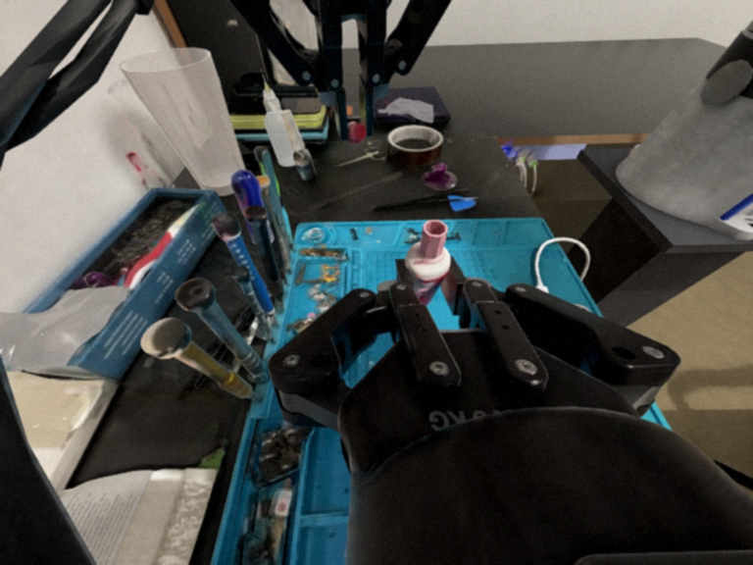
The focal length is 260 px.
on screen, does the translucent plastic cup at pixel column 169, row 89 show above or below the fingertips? The translucent plastic cup at pixel column 169, row 89 appears above the fingertips in the shot.
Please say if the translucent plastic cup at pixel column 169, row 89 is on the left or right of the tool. Should be left.
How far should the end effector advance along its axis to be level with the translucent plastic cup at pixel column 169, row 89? 15.7 cm or so.
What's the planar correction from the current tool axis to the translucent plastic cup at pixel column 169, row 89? You'd move 23.2 cm left and 12.1 cm up.
